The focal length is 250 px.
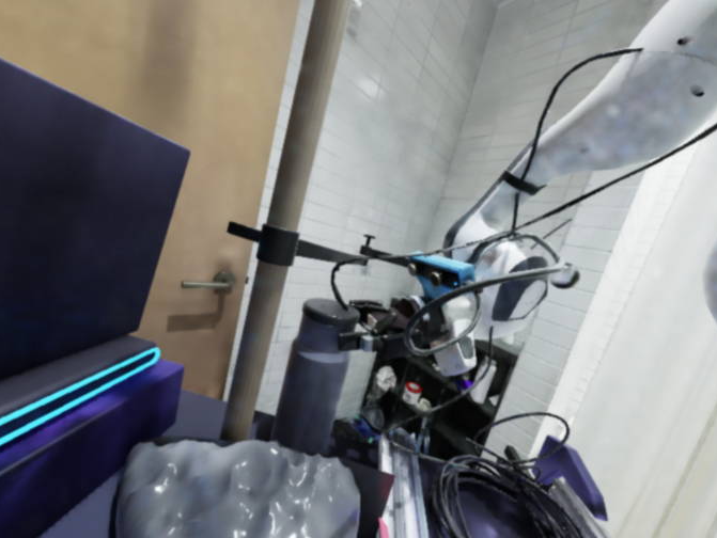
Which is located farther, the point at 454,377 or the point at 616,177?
the point at 454,377

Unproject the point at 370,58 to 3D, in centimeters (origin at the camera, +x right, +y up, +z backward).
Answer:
(6.0, 90.2, -114.8)

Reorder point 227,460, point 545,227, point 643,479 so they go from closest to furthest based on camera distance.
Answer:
point 227,460, point 643,479, point 545,227

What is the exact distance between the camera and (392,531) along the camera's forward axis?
9.80 inches

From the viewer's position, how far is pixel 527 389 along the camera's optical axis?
949mm

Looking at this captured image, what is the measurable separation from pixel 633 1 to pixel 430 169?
3.331 ft

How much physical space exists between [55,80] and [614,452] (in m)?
1.687

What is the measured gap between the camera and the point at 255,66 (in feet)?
2.494

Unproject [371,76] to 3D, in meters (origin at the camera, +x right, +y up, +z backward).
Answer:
(0.066, 0.845, -1.171)

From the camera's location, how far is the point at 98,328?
0.282 m

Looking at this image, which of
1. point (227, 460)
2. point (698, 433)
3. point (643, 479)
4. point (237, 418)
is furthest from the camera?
point (643, 479)

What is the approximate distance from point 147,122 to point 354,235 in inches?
33.61

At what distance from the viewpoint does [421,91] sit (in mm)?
1365

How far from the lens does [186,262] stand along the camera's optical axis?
758 millimetres

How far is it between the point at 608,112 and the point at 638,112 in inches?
1.00

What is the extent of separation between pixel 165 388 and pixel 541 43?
2.047 metres

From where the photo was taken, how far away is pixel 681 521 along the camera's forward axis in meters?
0.621

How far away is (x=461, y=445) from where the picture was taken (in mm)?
1169

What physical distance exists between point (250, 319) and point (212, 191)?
64.5cm

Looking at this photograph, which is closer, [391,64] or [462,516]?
[462,516]

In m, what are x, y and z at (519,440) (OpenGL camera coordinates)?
(0.652, -0.692, -0.943)

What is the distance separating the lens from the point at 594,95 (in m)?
0.288
